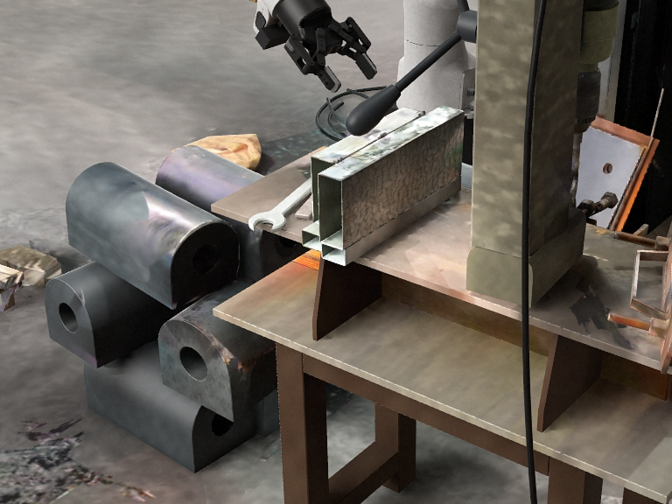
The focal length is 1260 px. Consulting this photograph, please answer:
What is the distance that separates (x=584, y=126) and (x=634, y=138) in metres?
1.106

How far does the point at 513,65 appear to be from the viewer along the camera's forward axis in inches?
52.44

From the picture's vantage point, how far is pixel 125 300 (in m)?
2.177

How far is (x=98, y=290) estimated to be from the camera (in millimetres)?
2153

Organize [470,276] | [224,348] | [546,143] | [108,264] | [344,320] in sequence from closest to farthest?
[546,143] < [470,276] < [344,320] < [224,348] < [108,264]

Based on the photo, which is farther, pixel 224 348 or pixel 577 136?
pixel 224 348

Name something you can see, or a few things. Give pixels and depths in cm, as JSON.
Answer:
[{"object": "silver combination spanner", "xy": [279, 213], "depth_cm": 167.6}, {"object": "dark rounded block", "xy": [143, 226], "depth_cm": 207.6}, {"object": "rectangular metal tubes", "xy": [352, 173], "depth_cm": 152.2}, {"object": "threaded metal bolt", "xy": [612, 200], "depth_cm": 193.8}, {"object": "black cable", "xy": [542, 3], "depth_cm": 127.2}, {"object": "rusty metal bracket", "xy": [660, 254], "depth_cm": 150.2}]

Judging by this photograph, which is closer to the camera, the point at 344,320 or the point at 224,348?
the point at 344,320

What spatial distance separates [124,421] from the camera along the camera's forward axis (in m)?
2.239

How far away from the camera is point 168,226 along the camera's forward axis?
2048 mm

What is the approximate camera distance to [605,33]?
1444mm

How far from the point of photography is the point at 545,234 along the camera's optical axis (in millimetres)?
1451

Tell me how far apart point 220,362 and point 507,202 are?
2.451 ft

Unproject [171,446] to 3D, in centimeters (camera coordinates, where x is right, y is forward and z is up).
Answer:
(-28.3, 216.2, -33.4)

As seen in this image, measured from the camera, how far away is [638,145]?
101.03 inches

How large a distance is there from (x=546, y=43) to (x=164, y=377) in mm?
1036

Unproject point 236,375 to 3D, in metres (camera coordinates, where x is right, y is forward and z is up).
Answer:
(-0.160, 2.024, -0.199)

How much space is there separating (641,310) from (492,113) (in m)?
0.274
